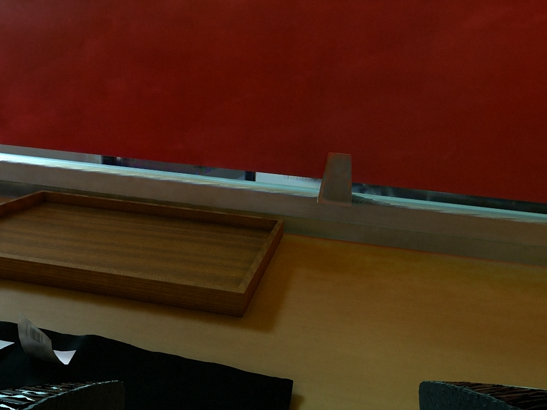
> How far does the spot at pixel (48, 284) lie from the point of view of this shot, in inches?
16.8 in.
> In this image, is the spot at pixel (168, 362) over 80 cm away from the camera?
No.
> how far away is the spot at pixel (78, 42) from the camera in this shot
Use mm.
678 mm.
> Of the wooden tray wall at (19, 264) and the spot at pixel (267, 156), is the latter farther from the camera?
Yes.
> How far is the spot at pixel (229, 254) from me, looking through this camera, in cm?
52.3 cm.
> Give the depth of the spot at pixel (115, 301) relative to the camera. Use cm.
40.9 cm.
